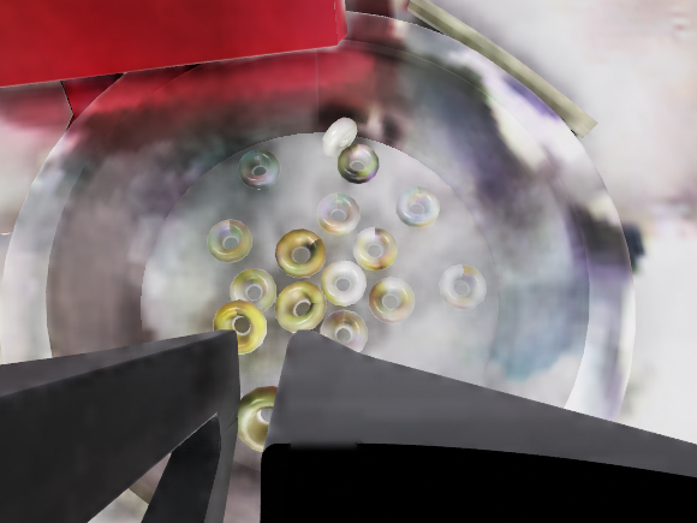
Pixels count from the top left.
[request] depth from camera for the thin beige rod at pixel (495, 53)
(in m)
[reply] 0.101
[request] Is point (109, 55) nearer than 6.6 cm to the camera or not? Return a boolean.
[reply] false
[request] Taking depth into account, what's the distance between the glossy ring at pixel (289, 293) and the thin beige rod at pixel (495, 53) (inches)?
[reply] 2.5
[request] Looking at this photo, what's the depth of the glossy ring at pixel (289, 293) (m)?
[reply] 0.104
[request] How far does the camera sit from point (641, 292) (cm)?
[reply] 9.2
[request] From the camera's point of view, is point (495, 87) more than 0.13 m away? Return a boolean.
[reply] false
